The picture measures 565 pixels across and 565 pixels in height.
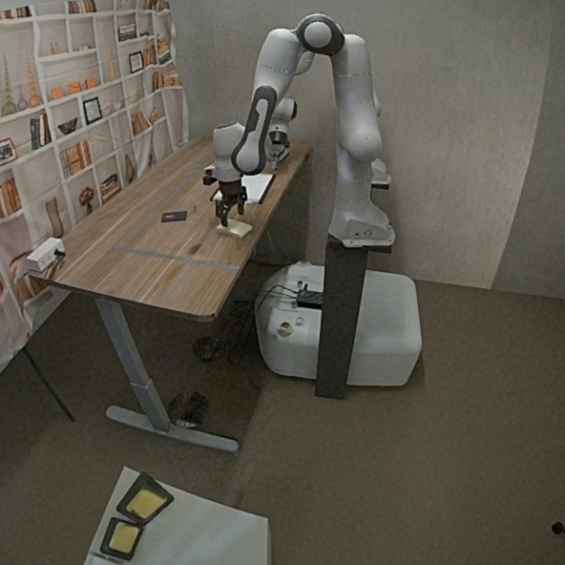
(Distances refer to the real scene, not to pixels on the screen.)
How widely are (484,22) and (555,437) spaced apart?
7.000 feet

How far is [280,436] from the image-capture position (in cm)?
158.5

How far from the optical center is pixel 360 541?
3.909ft

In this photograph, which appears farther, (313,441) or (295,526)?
(313,441)

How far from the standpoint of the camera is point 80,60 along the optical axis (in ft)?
3.667

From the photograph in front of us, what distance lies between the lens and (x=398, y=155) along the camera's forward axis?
77.93 inches

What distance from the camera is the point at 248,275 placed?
250.4 centimetres

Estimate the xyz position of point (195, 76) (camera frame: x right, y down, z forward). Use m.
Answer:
(-0.529, -1.220, 1.972)

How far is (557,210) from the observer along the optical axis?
1.874 meters

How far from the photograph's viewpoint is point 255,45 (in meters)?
1.787

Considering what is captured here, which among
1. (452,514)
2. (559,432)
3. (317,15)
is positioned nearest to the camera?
(317,15)

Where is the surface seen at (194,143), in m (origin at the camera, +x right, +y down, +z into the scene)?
(-0.527, -0.817, 2.081)

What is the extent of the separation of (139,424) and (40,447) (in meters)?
0.545

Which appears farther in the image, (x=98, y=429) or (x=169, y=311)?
(x=98, y=429)

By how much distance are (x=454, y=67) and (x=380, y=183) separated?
33.23 inches

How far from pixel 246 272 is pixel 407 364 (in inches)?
51.24

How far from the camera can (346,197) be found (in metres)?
1.113
